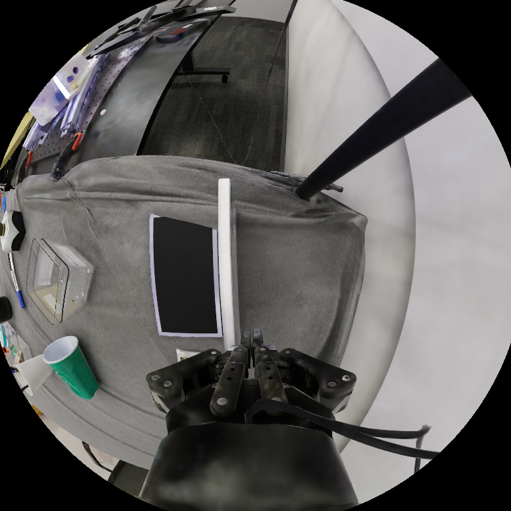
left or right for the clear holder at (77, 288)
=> left
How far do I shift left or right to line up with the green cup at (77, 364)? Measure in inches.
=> left: 13.1 in
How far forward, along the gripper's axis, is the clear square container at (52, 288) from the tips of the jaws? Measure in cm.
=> about 1.8 cm
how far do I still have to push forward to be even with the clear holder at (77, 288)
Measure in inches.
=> about 0.9 in
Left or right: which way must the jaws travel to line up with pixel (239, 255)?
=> left
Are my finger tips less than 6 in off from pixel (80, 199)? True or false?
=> false
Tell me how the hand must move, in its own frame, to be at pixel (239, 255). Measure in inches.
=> left: 0.8 in; up: 3.1 in; forward: 3.8 in
